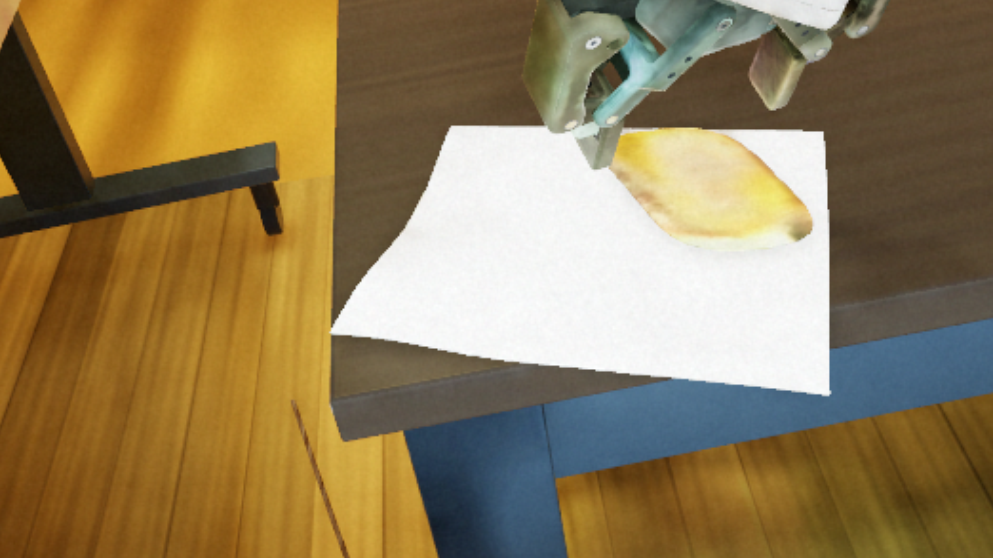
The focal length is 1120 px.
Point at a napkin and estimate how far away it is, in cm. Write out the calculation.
Location: (583, 277)
Edges: (410, 219), (829, 264)
Size in the image = sqrt((829 - 410)**2 + (264 - 219)**2) = 421 px
Actual size ~ 18.3 cm
Distance from the camera = focal length * actual size / size in the image = 1120 * 18.3 / 421 = 48.7 cm
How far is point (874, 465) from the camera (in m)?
1.27
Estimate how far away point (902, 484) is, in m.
1.25
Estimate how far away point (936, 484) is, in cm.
124.6
